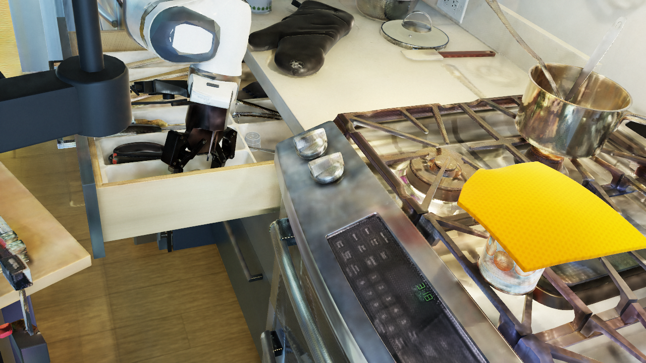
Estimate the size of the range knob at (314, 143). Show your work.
True span ≈ 5.4 cm
Endpoints: (295, 150), (327, 139)
Span in pixels = √((327 − 295)² + (150 − 139)²) = 34 px
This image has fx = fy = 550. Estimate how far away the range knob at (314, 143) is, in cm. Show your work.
Depth = focal length × true span / span in pixels = 550 × 5.4 / 34 = 87.4 cm
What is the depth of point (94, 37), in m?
0.232
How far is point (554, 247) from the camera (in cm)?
58.1
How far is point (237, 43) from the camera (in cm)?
91.4
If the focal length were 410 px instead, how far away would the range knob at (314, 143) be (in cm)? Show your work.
Depth = focal length × true span / span in pixels = 410 × 5.4 / 34 = 65.1 cm
